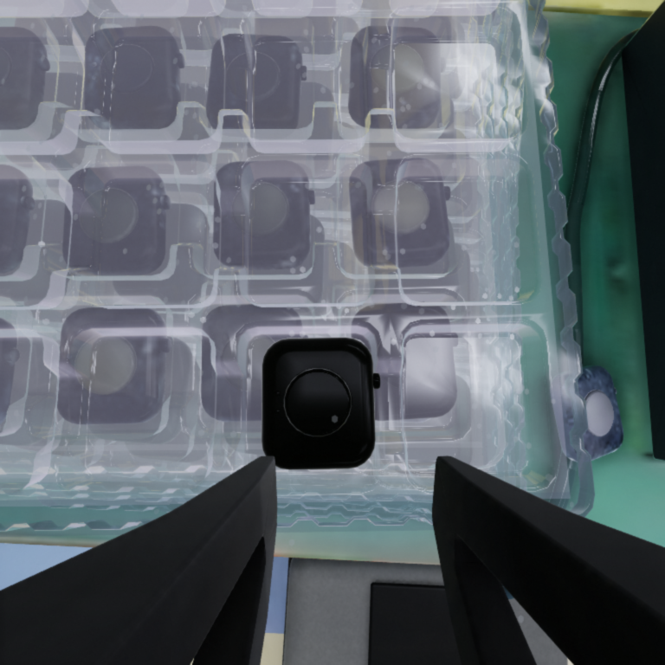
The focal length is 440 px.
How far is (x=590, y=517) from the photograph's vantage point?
0.228 meters

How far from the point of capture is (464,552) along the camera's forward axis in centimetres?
7.0

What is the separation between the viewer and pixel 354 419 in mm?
147

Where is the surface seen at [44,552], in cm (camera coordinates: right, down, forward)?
(-59.9, 45.9, 91.4)

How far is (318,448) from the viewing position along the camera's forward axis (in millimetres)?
145

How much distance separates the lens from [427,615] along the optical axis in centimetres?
71.0

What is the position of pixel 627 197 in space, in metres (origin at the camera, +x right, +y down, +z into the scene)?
(0.171, -0.078, 0.255)

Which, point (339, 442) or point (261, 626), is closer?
point (261, 626)

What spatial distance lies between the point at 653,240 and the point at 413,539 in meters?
0.200

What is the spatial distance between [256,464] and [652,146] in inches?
10.64

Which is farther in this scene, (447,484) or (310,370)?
(310,370)

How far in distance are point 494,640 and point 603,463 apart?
0.211 m

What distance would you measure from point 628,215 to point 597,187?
2.3 cm

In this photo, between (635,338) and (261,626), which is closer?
(261,626)

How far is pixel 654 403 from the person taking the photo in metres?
0.225

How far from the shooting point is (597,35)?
27.2 cm

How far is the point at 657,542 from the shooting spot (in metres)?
0.226
